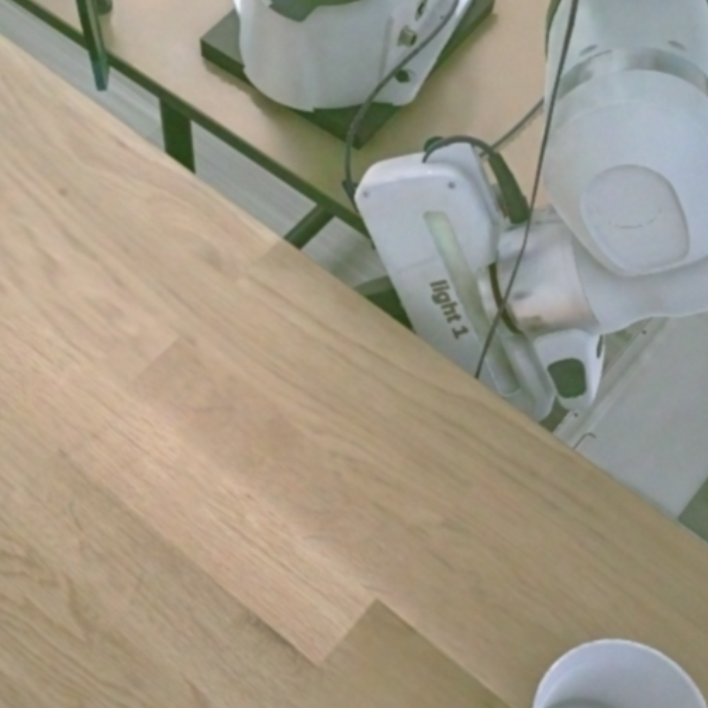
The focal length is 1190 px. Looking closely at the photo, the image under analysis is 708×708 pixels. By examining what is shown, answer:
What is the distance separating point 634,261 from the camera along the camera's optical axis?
0.656m

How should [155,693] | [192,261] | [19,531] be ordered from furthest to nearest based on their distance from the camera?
1. [192,261]
2. [19,531]
3. [155,693]

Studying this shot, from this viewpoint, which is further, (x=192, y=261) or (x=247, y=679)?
(x=192, y=261)

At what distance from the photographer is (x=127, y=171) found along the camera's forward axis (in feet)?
2.588

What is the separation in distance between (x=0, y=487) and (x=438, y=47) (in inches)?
21.89

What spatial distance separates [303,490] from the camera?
2.237 feet

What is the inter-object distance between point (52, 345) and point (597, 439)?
2.796 ft

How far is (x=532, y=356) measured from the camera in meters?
0.761

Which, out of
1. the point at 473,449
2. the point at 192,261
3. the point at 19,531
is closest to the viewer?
the point at 19,531

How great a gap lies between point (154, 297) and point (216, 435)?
0.342ft

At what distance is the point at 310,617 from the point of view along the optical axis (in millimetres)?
644

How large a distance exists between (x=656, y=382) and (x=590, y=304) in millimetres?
793

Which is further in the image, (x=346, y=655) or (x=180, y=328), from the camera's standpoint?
(x=180, y=328)

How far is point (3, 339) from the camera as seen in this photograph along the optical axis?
71.9 centimetres

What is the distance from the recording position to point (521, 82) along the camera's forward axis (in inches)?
40.70

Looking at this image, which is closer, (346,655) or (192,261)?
(346,655)

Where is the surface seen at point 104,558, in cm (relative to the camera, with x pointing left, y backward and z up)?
(13.8, -65.4, -11.3)

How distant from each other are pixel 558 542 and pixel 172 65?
57.2 cm

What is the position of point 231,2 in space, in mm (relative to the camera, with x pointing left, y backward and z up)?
(109, -1069, 314)

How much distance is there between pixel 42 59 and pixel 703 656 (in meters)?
1.701

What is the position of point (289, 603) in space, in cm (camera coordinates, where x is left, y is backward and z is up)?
(3.6, -64.8, -13.7)

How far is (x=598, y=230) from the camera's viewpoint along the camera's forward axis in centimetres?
64.2

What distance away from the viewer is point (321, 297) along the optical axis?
748 mm
